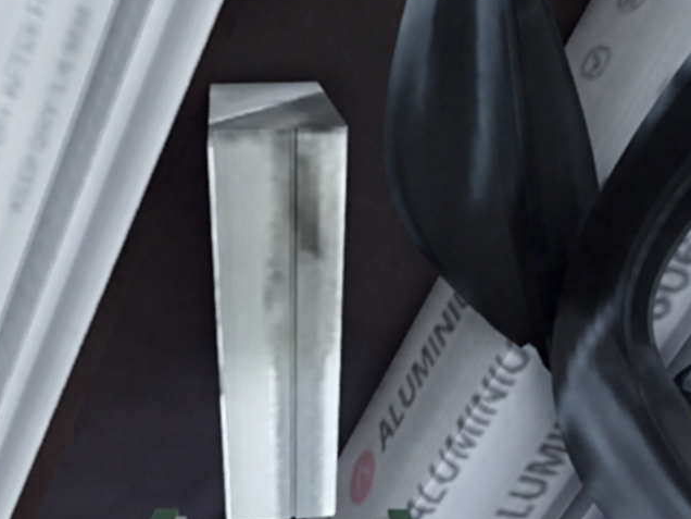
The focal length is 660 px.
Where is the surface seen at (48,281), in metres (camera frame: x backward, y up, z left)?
(-0.141, -0.005, 0.066)

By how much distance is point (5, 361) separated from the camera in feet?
0.51

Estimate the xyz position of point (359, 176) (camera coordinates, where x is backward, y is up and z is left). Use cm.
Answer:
(-20.0, 2.6, -0.4)

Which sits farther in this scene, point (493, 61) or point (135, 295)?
point (135, 295)

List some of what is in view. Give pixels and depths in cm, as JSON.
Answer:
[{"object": "profile offcut", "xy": [260, 303], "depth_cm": 15.8}]

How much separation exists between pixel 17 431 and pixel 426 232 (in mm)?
108

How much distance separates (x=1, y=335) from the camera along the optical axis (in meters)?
0.15

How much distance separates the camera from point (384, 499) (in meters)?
0.21

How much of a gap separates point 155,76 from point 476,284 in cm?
8.7

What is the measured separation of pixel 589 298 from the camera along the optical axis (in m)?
0.15

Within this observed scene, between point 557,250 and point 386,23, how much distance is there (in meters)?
0.08

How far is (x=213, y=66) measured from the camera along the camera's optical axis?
0.581ft

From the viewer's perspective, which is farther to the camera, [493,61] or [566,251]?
[566,251]

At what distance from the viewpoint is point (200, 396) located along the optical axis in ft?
0.74

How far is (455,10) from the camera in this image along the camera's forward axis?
0.12 m

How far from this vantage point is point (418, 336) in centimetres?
22.1

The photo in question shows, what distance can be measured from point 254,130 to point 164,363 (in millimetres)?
109

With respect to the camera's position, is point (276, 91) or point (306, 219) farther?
point (276, 91)
